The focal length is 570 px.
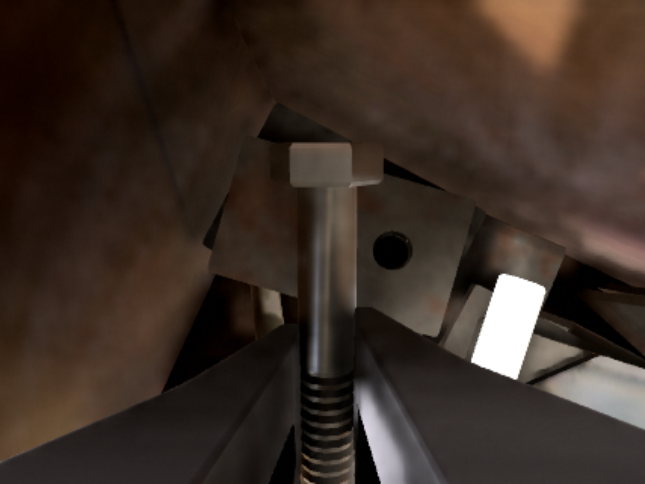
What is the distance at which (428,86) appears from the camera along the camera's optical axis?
3.36 inches

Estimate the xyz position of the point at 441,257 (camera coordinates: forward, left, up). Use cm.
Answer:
(12.6, -2.7, -0.4)

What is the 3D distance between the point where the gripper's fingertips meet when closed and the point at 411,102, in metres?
0.046

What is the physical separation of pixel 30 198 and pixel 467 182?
0.339ft

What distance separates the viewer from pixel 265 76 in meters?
0.132

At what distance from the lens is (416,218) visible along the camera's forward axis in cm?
12.6

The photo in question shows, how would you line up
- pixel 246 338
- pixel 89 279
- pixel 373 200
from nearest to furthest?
pixel 89 279, pixel 373 200, pixel 246 338

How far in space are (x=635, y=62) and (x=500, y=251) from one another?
0.092 m

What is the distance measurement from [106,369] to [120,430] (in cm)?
8.9

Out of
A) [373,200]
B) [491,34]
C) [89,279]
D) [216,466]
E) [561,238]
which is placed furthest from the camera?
[561,238]

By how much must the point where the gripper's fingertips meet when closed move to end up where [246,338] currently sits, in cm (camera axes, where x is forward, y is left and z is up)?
(10.2, 2.5, -1.4)

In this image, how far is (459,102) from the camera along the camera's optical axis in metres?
0.085

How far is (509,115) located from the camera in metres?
0.081

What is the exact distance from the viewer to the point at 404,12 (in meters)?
0.065

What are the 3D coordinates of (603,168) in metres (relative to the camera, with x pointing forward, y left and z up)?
(0.084, -0.042, 0.011)

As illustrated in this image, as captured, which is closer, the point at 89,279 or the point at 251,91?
the point at 89,279

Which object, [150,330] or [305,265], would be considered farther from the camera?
[150,330]

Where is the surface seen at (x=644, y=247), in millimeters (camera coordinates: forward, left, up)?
(120, -69, -1)

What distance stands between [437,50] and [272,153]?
2.4 centimetres

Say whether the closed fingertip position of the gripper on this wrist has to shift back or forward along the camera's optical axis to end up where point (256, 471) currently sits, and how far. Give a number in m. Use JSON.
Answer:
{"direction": "back", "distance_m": 0.038}

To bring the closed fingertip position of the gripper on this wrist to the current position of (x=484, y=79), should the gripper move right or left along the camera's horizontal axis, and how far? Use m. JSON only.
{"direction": "right", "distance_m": 0.020}

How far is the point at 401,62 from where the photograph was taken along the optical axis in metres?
0.081

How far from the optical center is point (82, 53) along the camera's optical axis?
0.061 meters

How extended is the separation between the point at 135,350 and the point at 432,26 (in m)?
0.101

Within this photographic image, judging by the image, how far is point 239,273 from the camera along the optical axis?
128 millimetres

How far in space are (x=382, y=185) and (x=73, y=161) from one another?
0.072 meters

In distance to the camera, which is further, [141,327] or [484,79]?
[141,327]
